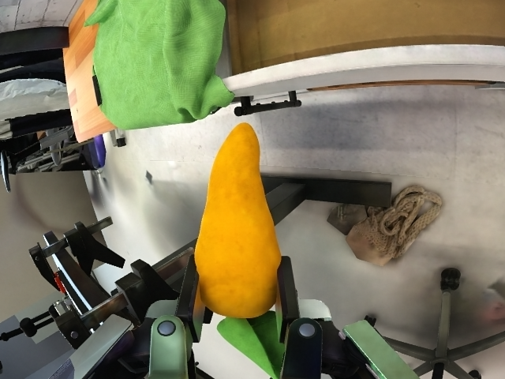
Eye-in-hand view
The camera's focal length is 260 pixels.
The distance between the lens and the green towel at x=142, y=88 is 24 cm.
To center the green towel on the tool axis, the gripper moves 11 cm to the left and 8 cm up.
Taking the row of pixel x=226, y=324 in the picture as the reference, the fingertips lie above it.
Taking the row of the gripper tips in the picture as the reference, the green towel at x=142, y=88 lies above it.
